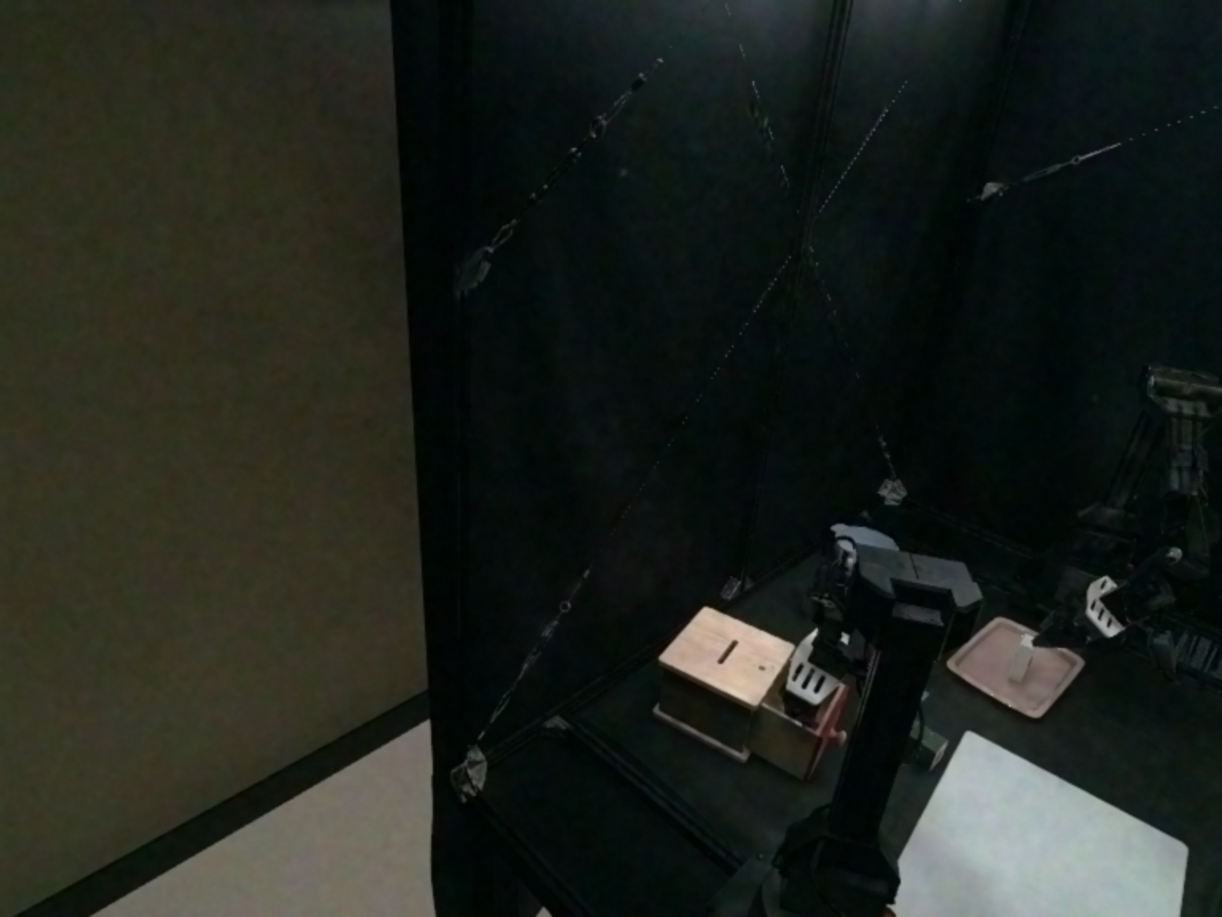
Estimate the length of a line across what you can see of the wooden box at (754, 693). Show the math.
Physical size ≈ 18.1 cm
Edge pixels: (723, 753), (782, 640)
Size in pixels = sqrt((782 - 723)^2 + (753 - 640)^2) = 127 px
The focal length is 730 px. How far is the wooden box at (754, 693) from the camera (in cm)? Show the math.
Depth = focal length * physical size / size in pixels = 730 * 18.1 / 127 = 104.0 cm
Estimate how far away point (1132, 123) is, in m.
1.228
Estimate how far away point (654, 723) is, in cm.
105.9
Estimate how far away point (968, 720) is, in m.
1.108
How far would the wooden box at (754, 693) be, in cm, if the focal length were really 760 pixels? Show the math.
Depth = focal length * physical size / size in pixels = 760 * 18.1 / 127 = 108.3 cm
